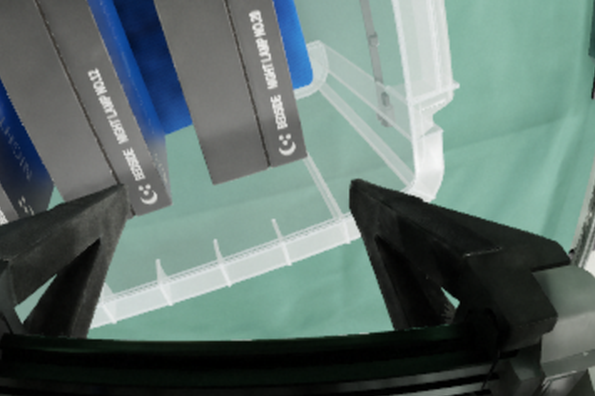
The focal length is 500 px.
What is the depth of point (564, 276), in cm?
8.2
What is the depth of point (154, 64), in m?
0.31
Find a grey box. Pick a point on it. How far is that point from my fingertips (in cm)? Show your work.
Where the fingertips would meet: pixel (238, 186), depth: about 16.1 cm
Grey box: pixel (214, 117), depth: about 24.0 cm
Ahead = object depth - fingertip depth = 24.0 - 16.1 = 7.9 cm
Right of the fingertips: about -1.0 cm
Down from the fingertips: about -3.0 cm
Total distance = sqrt(ahead^2 + right^2 + down^2) = sqrt(7.9^2 + (-1.0)^2 + (-3.0)^2) = 8.5 cm
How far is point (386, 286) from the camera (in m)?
0.14
